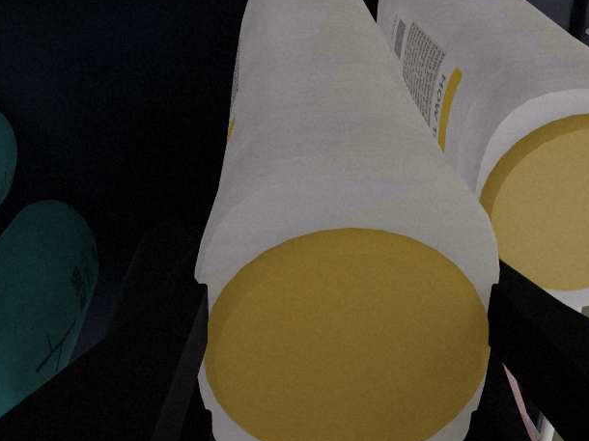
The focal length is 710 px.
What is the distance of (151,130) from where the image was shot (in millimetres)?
328

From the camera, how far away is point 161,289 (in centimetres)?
9.8

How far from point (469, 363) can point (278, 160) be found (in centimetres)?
4.1

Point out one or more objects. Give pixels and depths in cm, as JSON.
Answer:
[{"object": "white bottle", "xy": [322, 99], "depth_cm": 11.7}]

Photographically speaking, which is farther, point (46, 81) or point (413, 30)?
point (46, 81)

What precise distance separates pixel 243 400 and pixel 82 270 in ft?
0.750

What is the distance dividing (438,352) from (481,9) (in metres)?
0.117

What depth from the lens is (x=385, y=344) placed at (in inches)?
4.02

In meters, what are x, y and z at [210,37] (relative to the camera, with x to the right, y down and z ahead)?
(-0.037, -0.081, 0.309)

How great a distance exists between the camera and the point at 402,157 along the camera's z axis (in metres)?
0.098

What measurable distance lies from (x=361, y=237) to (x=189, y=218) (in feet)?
0.858

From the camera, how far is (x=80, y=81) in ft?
1.035

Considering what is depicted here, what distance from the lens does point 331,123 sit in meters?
0.109

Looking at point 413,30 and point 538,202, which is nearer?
point 538,202

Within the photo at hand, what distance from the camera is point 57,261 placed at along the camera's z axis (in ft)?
0.977

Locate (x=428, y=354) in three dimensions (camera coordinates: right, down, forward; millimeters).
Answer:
(19, 19, 103)

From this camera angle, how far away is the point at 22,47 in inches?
12.10

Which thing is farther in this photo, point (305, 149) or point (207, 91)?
point (207, 91)
